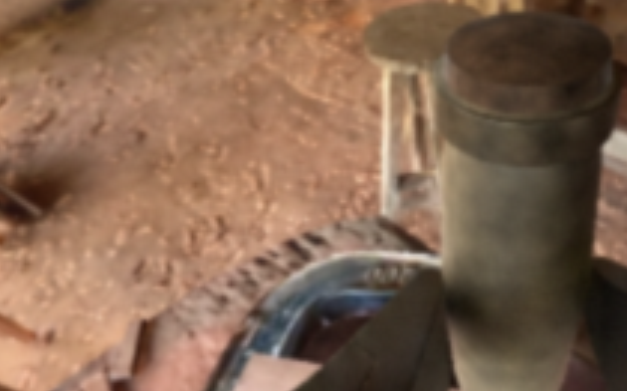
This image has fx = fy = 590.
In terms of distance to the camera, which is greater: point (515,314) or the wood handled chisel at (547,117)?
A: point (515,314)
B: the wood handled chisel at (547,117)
A
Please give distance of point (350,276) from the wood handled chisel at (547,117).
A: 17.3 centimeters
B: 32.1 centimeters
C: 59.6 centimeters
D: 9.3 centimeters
B
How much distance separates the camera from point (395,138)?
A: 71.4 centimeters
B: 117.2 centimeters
B
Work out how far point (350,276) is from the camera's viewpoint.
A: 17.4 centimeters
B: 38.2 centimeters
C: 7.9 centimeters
B
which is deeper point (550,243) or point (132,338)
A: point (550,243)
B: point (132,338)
B
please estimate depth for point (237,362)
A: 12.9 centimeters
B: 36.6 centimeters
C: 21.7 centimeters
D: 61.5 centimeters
B
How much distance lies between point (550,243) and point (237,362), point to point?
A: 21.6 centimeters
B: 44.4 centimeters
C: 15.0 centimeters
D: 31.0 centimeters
D
